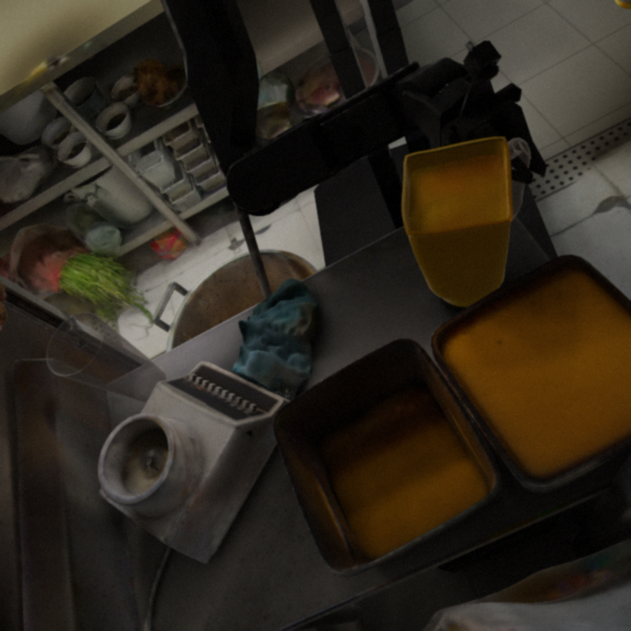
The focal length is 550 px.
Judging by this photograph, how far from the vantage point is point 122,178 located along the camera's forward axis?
190.7 cm

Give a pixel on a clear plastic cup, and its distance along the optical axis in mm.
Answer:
(72,358), 763 mm

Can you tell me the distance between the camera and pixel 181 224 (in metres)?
2.065

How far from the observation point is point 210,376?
2.459ft

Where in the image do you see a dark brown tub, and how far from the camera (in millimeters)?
(519,366), 561 millimeters

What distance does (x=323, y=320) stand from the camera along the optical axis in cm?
79.5

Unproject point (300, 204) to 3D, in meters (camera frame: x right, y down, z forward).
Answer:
(-0.058, -0.423, 2.093)

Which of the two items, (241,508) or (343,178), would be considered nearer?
(241,508)

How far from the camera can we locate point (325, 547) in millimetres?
549

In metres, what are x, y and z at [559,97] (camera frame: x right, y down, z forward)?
(0.846, -0.755, 1.892)

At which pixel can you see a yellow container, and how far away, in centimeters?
(467, 214), 55.7 centimeters

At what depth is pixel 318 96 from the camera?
196.8 centimetres

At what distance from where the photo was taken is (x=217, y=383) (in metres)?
0.739

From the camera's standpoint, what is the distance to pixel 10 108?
5.863 feet

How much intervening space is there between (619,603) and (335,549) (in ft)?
0.850

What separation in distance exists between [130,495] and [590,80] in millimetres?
1981

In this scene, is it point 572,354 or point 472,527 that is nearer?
point 572,354

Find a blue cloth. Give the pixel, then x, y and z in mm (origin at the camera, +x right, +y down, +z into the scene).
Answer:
(286,326), at (-41, 15, 762)

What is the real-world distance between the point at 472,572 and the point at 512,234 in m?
0.984

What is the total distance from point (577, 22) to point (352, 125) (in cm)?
175.0

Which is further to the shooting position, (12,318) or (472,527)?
(12,318)
